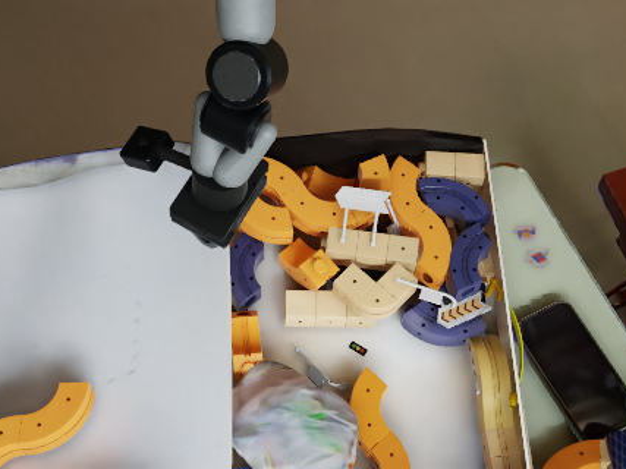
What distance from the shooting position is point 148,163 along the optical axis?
121.1 centimetres

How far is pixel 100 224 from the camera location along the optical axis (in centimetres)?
139.8

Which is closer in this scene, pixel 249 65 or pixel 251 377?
pixel 249 65

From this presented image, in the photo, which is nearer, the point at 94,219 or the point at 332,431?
the point at 332,431

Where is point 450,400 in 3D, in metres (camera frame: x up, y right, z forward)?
(-0.192, 0.159, 1.371)

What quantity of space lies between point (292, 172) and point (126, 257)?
0.221 meters

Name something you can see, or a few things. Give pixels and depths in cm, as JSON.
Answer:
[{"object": "phone", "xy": [578, 387], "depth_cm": 137.0}, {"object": "tan block", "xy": [466, 173], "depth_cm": 143.0}]

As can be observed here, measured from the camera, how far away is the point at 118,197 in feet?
4.638

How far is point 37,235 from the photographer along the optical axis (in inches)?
56.57

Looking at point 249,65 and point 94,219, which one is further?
point 94,219

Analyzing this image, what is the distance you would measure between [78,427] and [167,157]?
12.32 inches

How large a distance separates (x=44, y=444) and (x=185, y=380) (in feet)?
0.538

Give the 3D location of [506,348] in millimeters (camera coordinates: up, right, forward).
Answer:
(-131, 223, 1370)

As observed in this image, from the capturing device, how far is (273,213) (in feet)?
4.576

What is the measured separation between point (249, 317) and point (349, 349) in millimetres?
125

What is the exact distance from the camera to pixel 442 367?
4.556 ft

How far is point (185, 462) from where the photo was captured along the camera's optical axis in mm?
1238

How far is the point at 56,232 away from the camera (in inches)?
56.03
